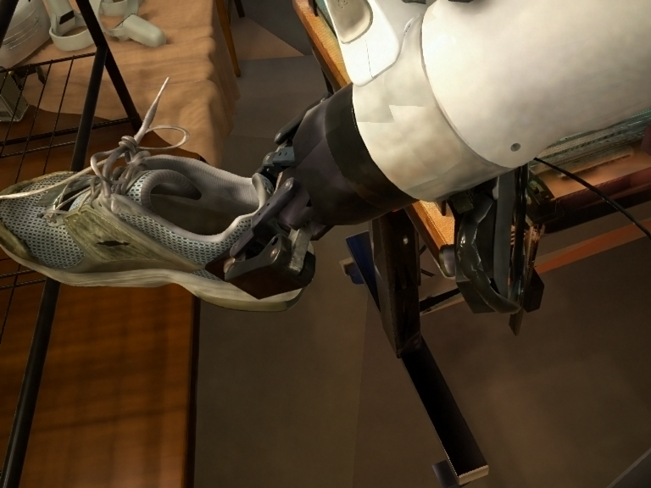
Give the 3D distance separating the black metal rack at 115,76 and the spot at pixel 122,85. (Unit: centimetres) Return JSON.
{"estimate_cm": 1.8}

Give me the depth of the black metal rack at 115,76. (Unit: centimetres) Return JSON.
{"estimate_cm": 89.5}

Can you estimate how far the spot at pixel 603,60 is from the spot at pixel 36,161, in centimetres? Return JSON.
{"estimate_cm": 90.5}

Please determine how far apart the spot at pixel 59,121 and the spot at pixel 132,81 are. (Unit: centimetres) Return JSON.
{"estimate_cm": 13.5}

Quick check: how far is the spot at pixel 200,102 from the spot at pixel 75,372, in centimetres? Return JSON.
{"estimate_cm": 47.6}

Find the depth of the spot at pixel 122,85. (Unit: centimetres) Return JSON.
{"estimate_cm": 91.0}

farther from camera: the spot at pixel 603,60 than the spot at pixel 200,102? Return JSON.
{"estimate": false}

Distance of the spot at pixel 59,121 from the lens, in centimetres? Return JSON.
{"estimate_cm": 101.7}

